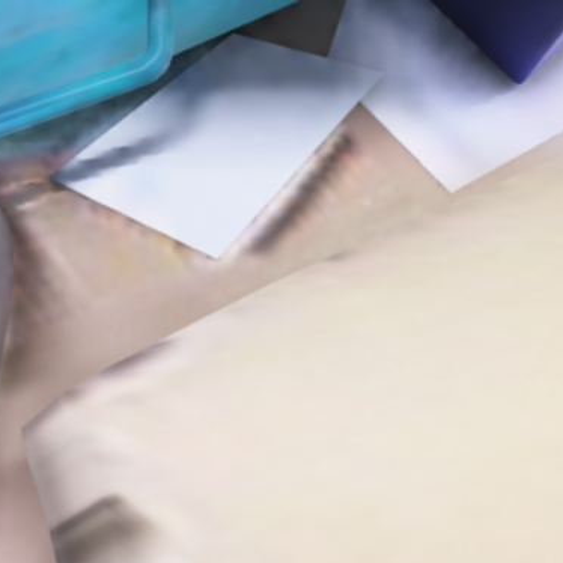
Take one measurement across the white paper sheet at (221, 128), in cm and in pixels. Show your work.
Actual size ≈ 7.6 cm
Opposite edges: (169, 82), (282, 184)
Apparent size = √((282 - 169)² + (184 - 82)²) = 152 px
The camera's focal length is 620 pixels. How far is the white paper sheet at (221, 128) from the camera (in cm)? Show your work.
Depth = focal length · actual size / apparent size = 620 · 7.6 / 152 = 31.0 cm
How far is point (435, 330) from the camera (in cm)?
20.0
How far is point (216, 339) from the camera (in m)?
0.201
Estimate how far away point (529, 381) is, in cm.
19.0
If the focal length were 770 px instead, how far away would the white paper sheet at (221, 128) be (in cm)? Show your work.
Depth = focal length · actual size / apparent size = 770 · 7.6 / 152 = 38.5 cm
